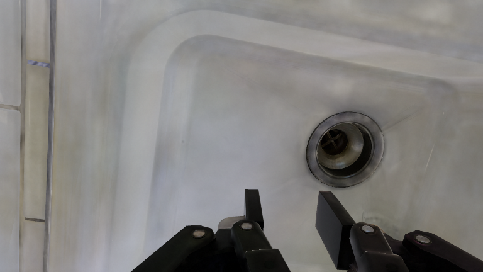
- how far is point [100, 194] in front of gripper along the direction its pointing
(in cm) Roughly is fine.
- Looking down the gripper's axis, the fingertips are behind point [100, 194] by 6 centimetres.
- Do I correct left or right to get aligned with point [153, 74]?
- Point [153, 74] is positioned to the gripper's left.
- Is point [100, 194] on the left or right of the gripper as seen in the photo?
- To bring the tool in line with point [100, 194], nudge it left.
- How far off are the gripper fingertips from point [105, 203]? (in cm) Roughly is fine.
- The gap between the jaw tips and point [105, 203] is about 14 centimetres.
- In the gripper frame, how far must I translate up or down so I'm aligned with point [153, 74]? (in cm) Roughly is fine.
- On the wrist cam picture, point [153, 74] is away from where the fingers aim, vertically, by 7 centimetres up.
